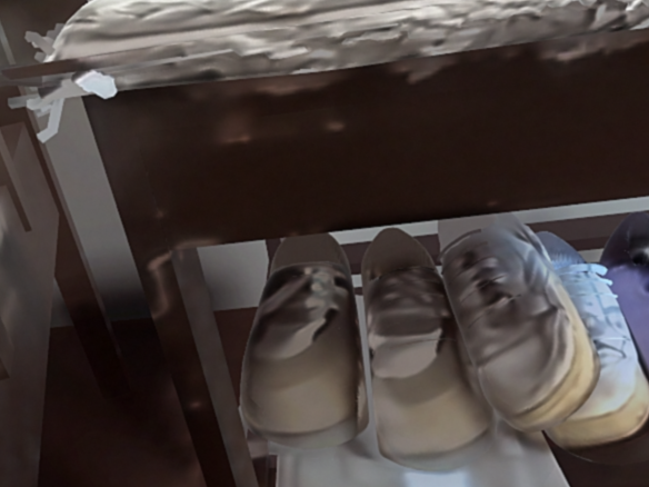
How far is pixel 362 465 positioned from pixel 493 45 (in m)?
0.360

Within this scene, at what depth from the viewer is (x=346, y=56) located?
241 millimetres

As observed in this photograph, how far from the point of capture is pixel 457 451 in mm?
466

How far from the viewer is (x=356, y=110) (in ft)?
0.902

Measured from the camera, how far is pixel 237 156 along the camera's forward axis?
0.284 meters

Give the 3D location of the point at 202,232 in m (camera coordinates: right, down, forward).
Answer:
(-0.058, -0.005, 0.303)

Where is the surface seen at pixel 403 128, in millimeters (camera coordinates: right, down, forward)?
(34, -49, 279)

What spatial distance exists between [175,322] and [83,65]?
14.0 cm

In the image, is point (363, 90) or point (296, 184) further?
point (296, 184)

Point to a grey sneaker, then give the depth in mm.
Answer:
(511, 311), 477 mm

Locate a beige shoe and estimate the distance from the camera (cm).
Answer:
(299, 351), 52.3 cm

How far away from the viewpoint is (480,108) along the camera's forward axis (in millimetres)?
275

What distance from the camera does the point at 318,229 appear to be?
0.993 feet

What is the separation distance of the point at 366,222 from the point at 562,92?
9.9 centimetres

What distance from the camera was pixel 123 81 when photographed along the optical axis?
0.247m

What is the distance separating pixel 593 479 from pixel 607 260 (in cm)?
21.6

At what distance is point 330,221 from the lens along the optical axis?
0.987 ft

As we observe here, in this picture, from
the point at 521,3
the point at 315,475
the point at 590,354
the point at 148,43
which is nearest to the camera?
the point at 521,3

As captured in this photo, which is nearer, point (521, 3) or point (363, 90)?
point (521, 3)
